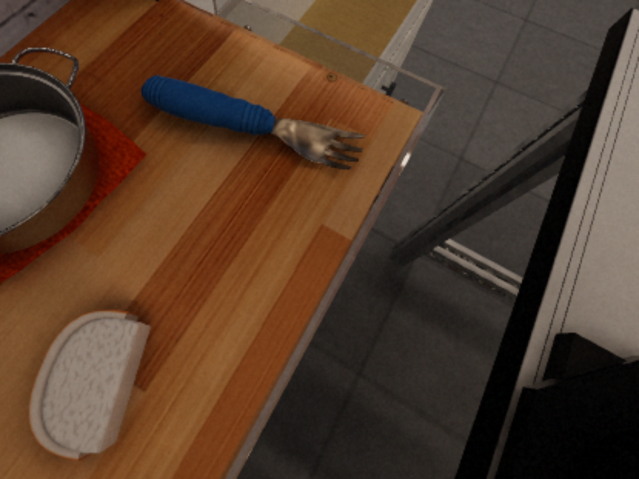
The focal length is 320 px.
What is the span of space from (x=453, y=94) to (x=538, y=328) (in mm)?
952

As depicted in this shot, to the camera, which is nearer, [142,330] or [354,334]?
[142,330]

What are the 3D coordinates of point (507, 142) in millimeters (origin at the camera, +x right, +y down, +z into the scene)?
(492, -264, 955)

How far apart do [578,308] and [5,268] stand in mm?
307

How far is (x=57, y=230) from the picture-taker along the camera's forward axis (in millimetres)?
148

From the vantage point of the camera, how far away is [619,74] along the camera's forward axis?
0.893 feet

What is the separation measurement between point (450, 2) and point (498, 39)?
202 millimetres

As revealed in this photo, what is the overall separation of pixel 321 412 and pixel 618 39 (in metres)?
0.663

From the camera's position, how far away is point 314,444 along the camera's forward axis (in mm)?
634

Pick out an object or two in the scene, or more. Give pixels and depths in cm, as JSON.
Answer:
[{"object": "silver metal pot", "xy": [33, 154], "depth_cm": 16.1}, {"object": "white half-round block", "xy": [91, 396], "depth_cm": 12.2}, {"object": "orange cloth", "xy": [110, 171], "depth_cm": 16.8}, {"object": "fork", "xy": [304, 134], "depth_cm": 19.8}]

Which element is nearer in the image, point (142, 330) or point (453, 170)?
point (142, 330)

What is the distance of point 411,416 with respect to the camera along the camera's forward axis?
684 millimetres

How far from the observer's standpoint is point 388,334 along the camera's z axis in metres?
0.728

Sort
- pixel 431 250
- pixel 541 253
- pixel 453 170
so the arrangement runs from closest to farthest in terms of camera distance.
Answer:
pixel 541 253 → pixel 431 250 → pixel 453 170

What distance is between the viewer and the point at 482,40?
1.077 m

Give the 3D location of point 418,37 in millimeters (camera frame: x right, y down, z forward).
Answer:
(290, -627, 1043)

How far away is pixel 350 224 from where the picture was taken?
18.9 cm

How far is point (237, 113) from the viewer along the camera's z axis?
0.589 ft
